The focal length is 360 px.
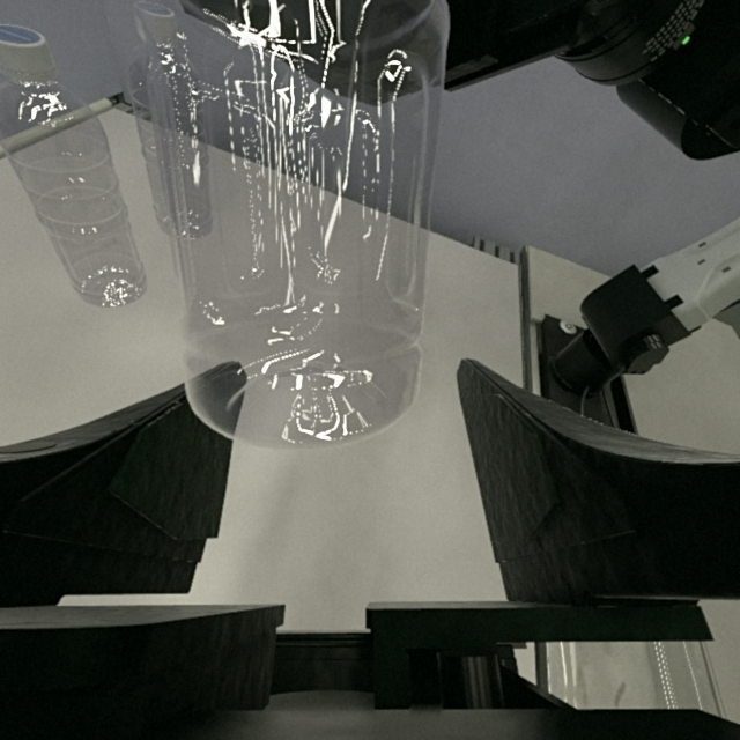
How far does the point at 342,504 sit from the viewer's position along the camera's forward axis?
12.51 inches

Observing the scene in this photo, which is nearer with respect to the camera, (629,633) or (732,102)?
(629,633)

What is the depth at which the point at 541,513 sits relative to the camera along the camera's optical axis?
0.077m

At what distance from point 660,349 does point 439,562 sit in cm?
28.4

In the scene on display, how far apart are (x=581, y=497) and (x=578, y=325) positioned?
1.822 feet

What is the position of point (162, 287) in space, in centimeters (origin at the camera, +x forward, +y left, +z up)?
(40.2, 22.9, 9.1)

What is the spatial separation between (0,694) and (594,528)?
7.2cm

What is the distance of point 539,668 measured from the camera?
30.1cm

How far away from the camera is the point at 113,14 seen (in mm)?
545

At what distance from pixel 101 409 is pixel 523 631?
356mm

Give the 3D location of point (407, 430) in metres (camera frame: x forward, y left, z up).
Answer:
(0.378, -0.039, -0.063)

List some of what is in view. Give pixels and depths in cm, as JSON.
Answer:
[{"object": "clear plastic bottle", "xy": [286, 320], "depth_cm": 7.3}]

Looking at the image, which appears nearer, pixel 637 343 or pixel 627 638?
pixel 627 638

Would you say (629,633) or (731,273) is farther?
(731,273)

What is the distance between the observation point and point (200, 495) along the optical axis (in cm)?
11.0

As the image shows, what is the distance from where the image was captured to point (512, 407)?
91 millimetres

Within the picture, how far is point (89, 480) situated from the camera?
0.069 meters

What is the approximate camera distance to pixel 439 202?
0.648 meters
